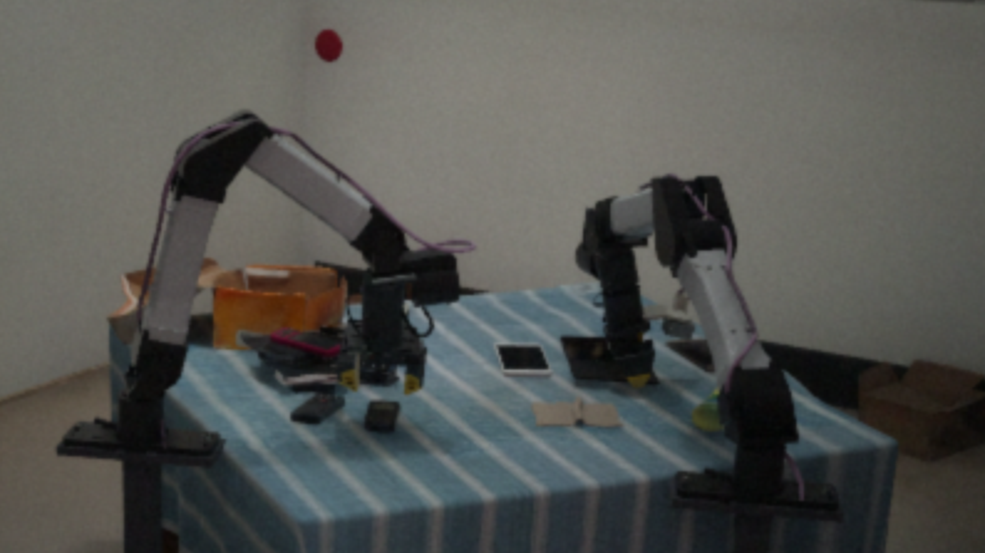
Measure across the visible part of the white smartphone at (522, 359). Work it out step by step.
Physical span: about 7.7 cm
Edges: (496, 359), (545, 359)
Apparent span = 545 - 496 = 49 px
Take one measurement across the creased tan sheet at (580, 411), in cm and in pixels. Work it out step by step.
Physical span: about 12.1 cm
Edges: (534, 411), (617, 411)
Apparent span = 617 - 534 = 83 px
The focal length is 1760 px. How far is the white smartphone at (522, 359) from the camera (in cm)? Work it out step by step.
Distance from the camera = focal length * physical span / apparent span = 1760 * 7.7 / 49 = 276.6 cm
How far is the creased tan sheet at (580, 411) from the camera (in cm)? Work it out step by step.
Distance from the camera = focal length * physical span / apparent span = 1760 * 12.1 / 83 = 256.6 cm
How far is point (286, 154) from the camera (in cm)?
222.5
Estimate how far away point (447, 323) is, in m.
2.94
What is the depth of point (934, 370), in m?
3.92
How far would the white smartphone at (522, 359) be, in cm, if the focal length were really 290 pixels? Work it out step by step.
Distance from the camera = focal length * physical span / apparent span = 290 * 7.7 / 49 = 45.6 cm
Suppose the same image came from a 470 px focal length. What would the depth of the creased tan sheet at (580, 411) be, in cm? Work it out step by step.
Distance from the camera = focal length * physical span / apparent span = 470 * 12.1 / 83 = 68.5 cm
